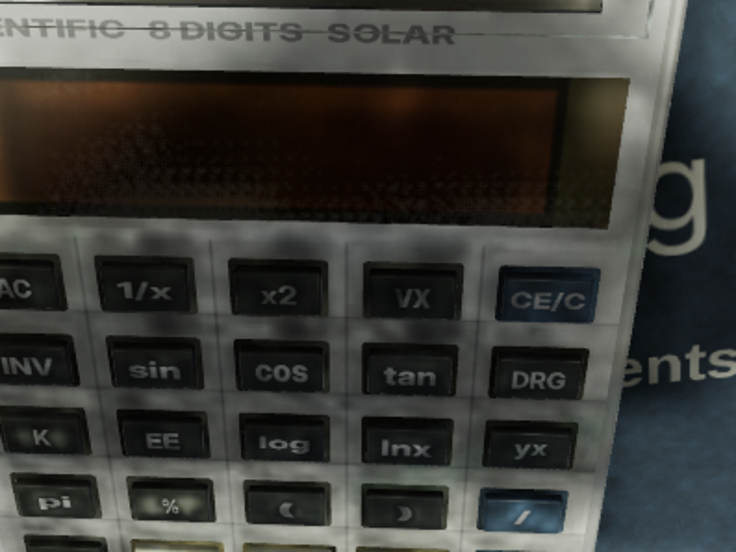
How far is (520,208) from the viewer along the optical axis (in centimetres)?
12.3

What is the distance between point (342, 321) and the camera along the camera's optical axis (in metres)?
0.133

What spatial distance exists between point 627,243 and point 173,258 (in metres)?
0.043

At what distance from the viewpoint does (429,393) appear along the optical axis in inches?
5.40

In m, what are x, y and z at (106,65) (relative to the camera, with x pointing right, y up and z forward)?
(-0.023, 0.018, 0.114)

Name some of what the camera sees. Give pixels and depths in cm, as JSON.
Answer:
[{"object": "grey calculator", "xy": [405, 236], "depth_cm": 12.5}]

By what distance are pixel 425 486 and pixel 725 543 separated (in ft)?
0.145

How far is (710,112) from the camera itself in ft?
0.419

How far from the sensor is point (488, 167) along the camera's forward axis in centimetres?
12.0

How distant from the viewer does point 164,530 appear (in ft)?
0.504

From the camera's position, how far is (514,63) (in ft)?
0.372

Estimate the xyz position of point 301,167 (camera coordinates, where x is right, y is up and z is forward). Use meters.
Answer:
(-0.006, 0.010, 0.121)

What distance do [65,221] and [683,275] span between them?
0.209 feet

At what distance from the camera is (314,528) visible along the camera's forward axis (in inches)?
6.01
